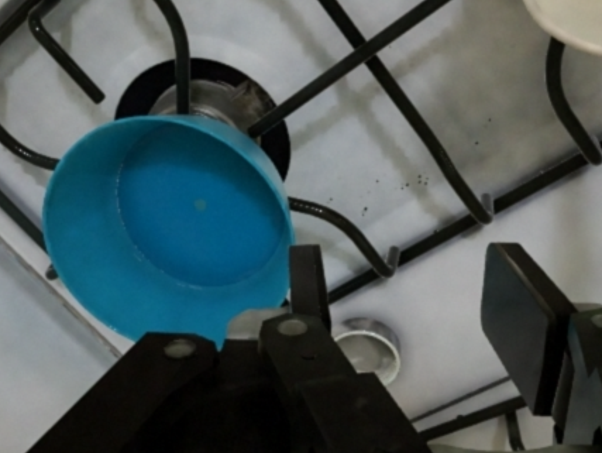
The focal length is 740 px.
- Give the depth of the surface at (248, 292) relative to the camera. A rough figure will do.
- 38 centimeters
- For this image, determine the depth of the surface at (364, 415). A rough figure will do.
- 9 centimeters
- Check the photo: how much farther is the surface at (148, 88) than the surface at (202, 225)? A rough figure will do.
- 8 centimeters
